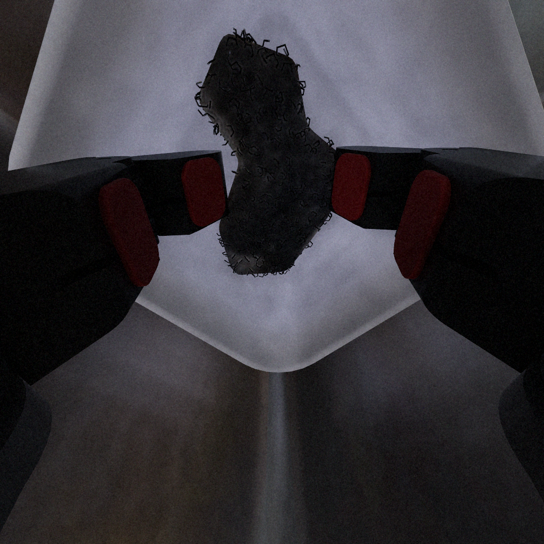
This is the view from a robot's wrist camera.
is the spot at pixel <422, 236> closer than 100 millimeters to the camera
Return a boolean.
True
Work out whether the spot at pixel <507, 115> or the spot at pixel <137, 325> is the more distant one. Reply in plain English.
Between the spot at pixel <507, 115> and the spot at pixel <137, 325>, the one lying at greater depth is the spot at pixel <137, 325>.
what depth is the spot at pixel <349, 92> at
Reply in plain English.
Looking through the camera, the spot at pixel <349, 92> is about 144 millimeters away.
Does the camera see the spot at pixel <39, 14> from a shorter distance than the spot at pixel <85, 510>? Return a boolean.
False
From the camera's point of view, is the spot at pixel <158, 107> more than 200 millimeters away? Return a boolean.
False
